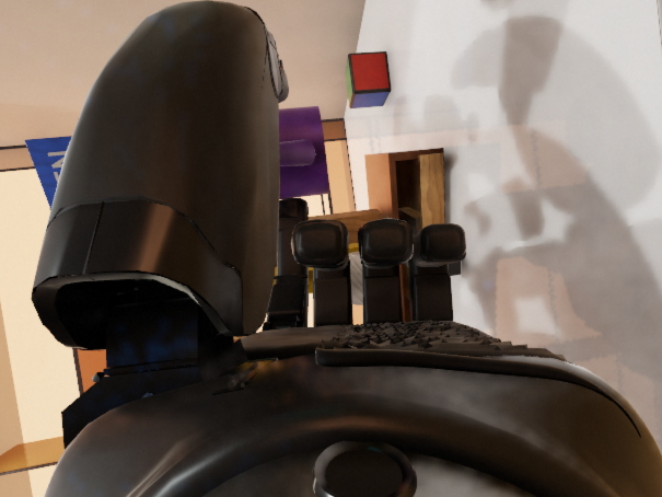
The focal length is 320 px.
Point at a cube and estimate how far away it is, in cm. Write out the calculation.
Location: (372, 80)
Opposite edges: (345, 82), (389, 77)
Apparent size = sqrt((389 - 345)^2 + (82 - 77)^2) = 44 px
Physical size ≈ 4.3 cm
Depth = focal length * physical size / apparent size = 320 * 4.3 / 44 = 31.3 cm
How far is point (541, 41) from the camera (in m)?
0.11
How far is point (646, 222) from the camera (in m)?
0.08
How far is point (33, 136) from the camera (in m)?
0.56
